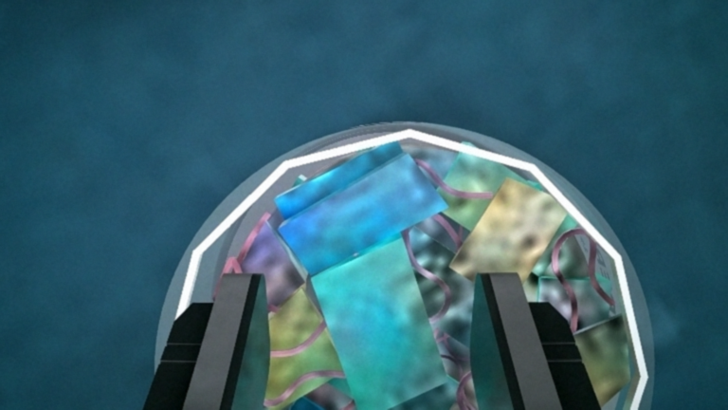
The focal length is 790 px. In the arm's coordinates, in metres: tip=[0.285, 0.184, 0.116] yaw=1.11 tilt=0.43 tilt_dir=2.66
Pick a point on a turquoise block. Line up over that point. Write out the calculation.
Turquoise block: pixel (376, 349)
Spot straight below the gripper: (368, 309)
Offset right in the picture ≈ 0.002 m
Offset up in the picture ≈ -0.008 m
Picture right, in the arm's axes = (cos(yaw), sin(yaw)) = (cos(1.11), sin(1.11)) = (0.445, 0.896)
Picture up, in the arm's axes = (-sin(yaw), cos(yaw)) = (-0.896, 0.445)
Move = offset right × picture right + offset up × picture up = 0.002 × (0.445, 0.896) + (-0.008) × (-0.896, 0.445) = (0.008, -0.002) m
New position = tip + move = (0.285, 0.184) + (0.008, -0.002) = (0.293, 0.182) m
Length of the move = √(0.008² + (-0.002)²) = 0.008 m
Lined up already (within 0.02 m)? 0.008 < 0.02, so yes
